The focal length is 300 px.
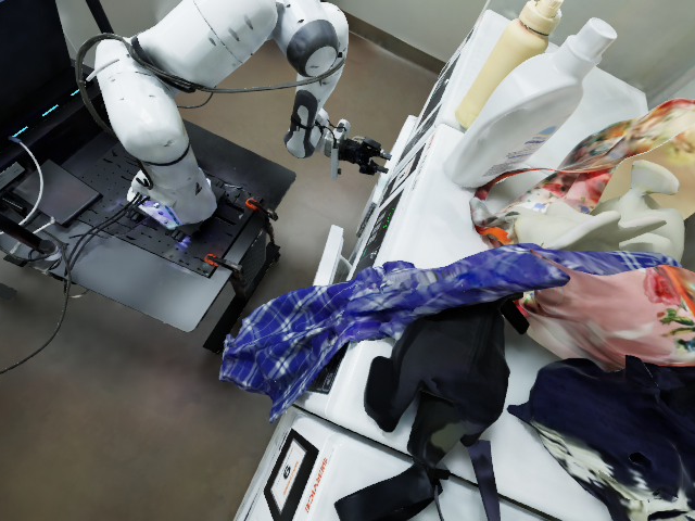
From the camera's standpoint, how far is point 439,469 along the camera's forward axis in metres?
0.361

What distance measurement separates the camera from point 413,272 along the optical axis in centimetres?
42.6

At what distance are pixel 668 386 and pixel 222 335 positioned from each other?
1433mm

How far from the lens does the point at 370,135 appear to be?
2262 mm

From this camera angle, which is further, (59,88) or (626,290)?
(59,88)

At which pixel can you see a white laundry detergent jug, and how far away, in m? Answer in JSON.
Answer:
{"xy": [488, 140], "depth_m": 0.543}

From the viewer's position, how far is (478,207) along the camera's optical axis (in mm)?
587

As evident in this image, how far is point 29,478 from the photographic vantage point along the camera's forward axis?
3.763ft

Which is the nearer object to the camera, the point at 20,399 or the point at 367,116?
the point at 20,399

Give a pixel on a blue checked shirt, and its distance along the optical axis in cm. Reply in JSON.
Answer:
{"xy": [286, 348], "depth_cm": 56.7}

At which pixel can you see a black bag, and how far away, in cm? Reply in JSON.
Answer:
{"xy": [433, 361], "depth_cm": 38.1}

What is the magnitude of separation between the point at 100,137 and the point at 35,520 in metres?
1.376

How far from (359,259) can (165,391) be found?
3.896ft

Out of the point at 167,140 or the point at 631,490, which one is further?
the point at 167,140

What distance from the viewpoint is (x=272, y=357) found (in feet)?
1.926

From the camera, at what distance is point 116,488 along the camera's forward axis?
1.179 metres

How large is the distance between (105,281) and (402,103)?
246.5 centimetres

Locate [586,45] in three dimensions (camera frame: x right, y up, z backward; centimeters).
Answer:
(34.1, 30.6, -40.8)

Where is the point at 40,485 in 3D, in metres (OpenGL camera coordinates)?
(-1.142, -0.842, -1.144)

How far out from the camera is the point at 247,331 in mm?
666
